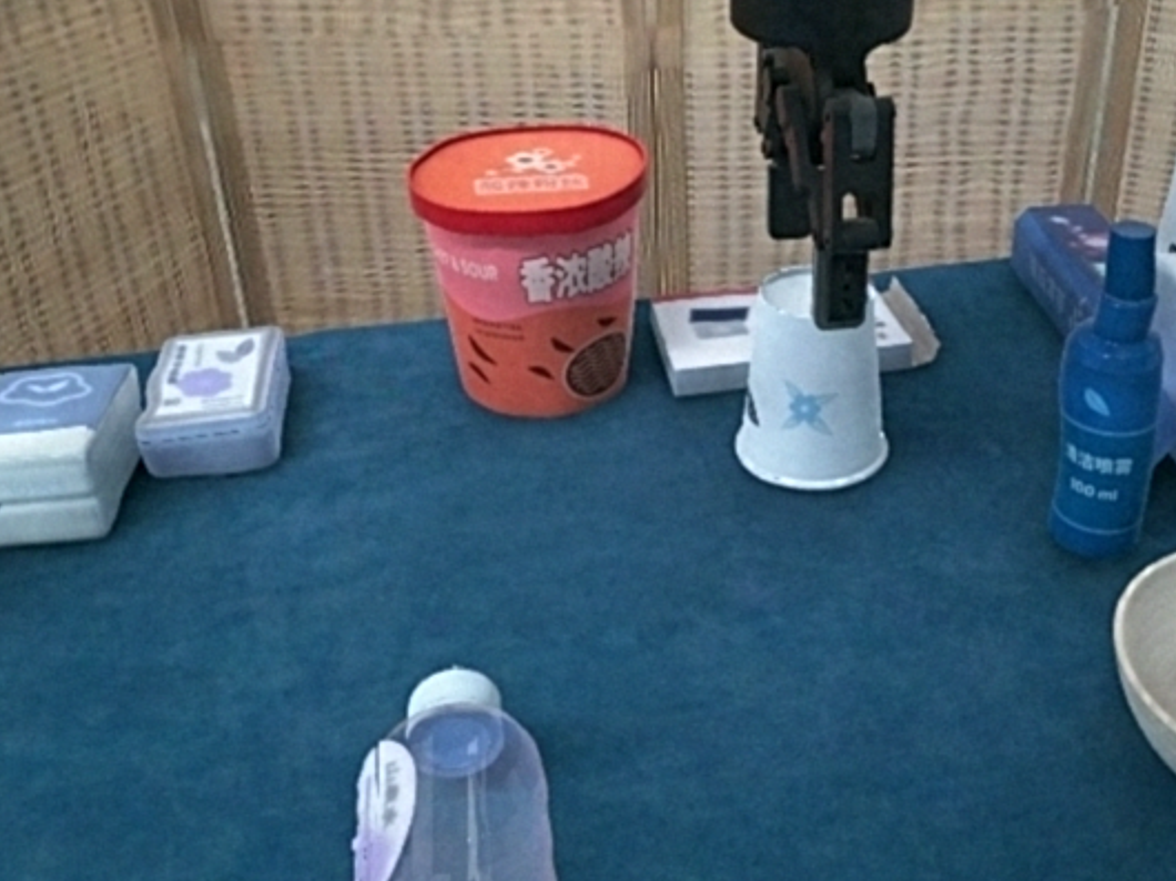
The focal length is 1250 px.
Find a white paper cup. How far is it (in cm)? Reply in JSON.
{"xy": [828, 409], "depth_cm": 56.8}
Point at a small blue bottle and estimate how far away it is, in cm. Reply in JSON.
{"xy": [1097, 362], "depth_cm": 49.8}
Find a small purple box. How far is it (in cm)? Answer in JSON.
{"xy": [203, 396], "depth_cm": 59.2}
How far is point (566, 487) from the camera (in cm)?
58.3
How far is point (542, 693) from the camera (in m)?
0.468
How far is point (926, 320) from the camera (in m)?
0.732
